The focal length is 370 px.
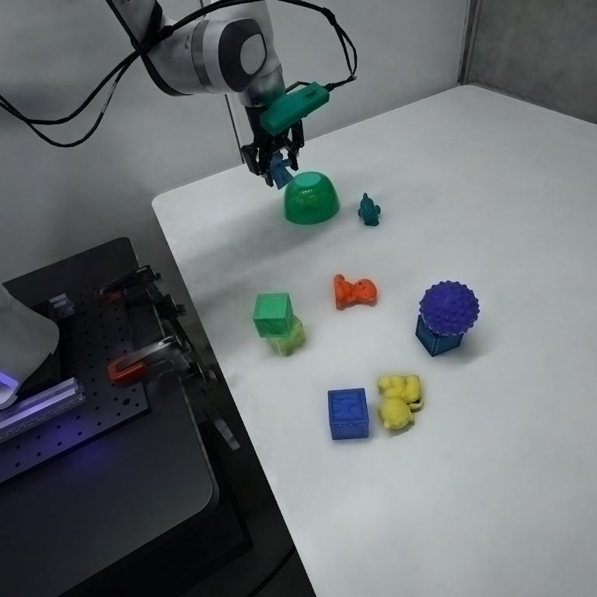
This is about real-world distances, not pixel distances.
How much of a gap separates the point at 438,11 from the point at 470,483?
1.346 meters

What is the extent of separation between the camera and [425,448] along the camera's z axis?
52.2 centimetres

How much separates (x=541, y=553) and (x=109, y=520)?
0.496m

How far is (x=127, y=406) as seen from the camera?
0.493m

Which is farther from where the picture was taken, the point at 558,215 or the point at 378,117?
the point at 378,117

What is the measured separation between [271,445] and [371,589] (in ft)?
0.698

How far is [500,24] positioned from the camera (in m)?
1.177

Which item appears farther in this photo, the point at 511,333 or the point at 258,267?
the point at 258,267

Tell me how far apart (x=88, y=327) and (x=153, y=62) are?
0.426m

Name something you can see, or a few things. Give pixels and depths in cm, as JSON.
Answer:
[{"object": "orange-red toy", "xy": [368, 287], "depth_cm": 69.8}, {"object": "yellow toy", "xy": [400, 396], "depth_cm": 54.7}, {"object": "green bowl", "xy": [308, 187], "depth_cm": 88.0}, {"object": "purple ball", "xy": [459, 308], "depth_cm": 52.5}, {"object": "blue block", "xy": [350, 419], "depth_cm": 51.0}, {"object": "green cube", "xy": [273, 313], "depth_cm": 58.9}]

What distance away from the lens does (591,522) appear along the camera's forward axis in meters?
0.439

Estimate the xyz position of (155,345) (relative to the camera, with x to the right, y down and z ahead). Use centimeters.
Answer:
(-20.0, 6.6, 51.5)

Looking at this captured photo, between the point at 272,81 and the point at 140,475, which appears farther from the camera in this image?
the point at 272,81

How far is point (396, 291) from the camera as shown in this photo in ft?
2.386

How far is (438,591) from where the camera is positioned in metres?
0.416

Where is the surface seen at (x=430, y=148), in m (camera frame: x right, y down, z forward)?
(0.389, -0.442, 1.086)

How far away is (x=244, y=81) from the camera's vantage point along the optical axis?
0.550m

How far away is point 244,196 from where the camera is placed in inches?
41.26
